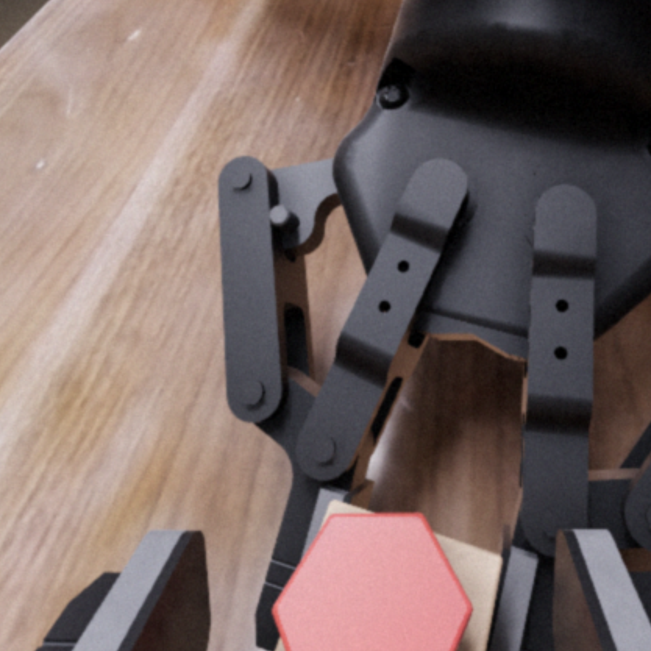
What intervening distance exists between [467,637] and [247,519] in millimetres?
86

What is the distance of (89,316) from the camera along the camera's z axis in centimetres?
21.5

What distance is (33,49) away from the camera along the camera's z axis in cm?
30.1

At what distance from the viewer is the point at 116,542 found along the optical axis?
17.8 centimetres

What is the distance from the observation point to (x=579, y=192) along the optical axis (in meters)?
0.112

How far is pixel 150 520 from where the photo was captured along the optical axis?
0.179m

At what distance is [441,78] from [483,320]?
0.175 feet

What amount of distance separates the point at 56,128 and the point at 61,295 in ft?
0.297

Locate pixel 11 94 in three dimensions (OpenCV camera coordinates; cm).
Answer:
(-13.8, -10.9, 28.3)

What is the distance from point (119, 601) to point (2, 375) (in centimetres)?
14.1

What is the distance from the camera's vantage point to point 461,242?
12.6cm

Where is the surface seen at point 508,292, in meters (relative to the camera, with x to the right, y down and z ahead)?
(0.039, -0.008, 0.123)

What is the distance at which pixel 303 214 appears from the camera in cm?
14.4

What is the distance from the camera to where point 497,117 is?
0.412 ft

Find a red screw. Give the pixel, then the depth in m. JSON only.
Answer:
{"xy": [398, 609], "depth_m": 0.087}
